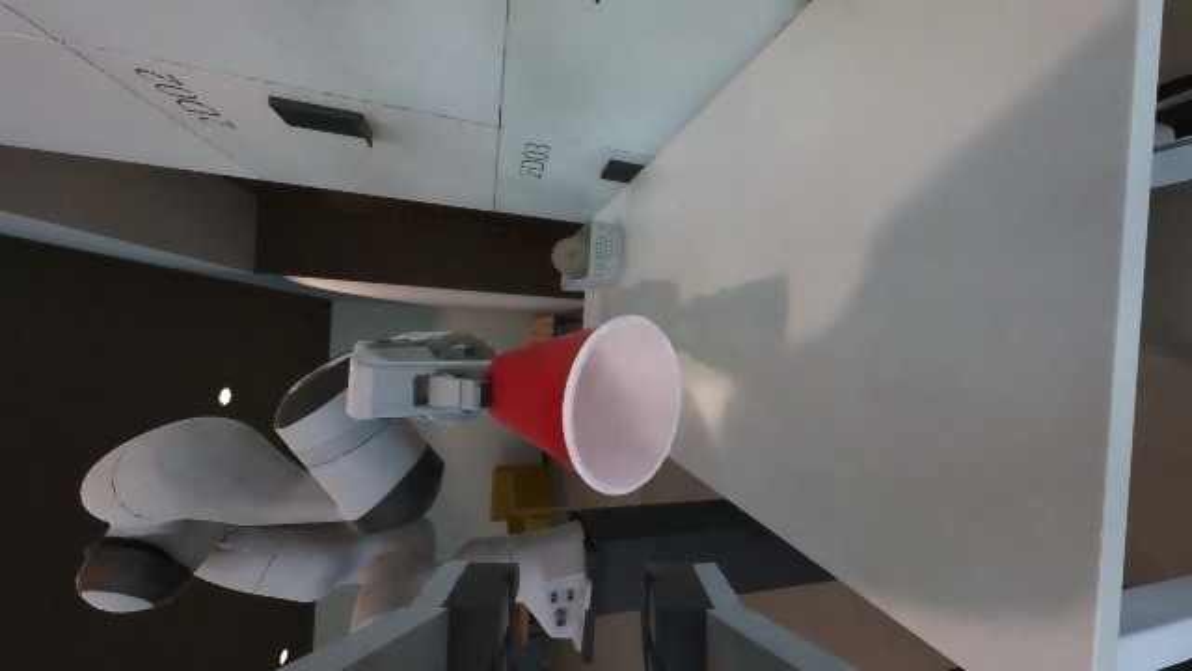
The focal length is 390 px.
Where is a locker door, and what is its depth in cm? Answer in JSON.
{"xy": [406, 146], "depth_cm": 58.5}
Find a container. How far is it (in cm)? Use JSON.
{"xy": [608, 276], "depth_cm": 66.1}
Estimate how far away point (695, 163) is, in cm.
44.1
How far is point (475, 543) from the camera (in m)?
0.729
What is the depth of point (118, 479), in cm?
40.5
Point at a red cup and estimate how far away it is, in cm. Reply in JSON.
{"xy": [611, 412], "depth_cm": 26.9}
